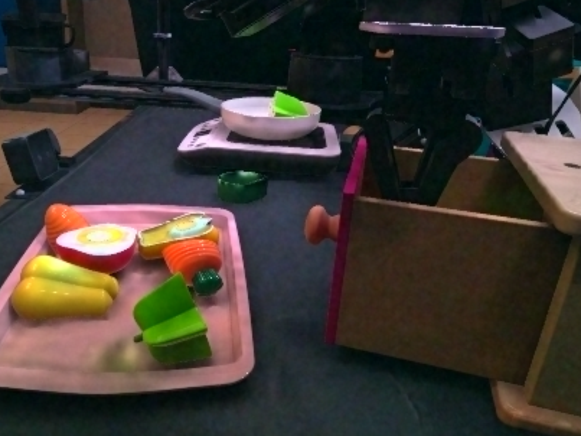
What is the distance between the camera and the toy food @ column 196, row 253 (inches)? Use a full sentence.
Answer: Measured from the camera, the toy food @ column 196, row 253 is 12.4 inches away.
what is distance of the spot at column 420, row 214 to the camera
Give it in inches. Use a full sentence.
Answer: The camera is separated from the spot at column 420, row 214 by 9.5 inches.
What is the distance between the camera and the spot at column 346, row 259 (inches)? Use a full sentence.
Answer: The spot at column 346, row 259 sits 10.1 inches from the camera.
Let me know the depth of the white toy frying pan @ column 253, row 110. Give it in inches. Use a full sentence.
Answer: The distance from the camera to the white toy frying pan @ column 253, row 110 is 25.3 inches.
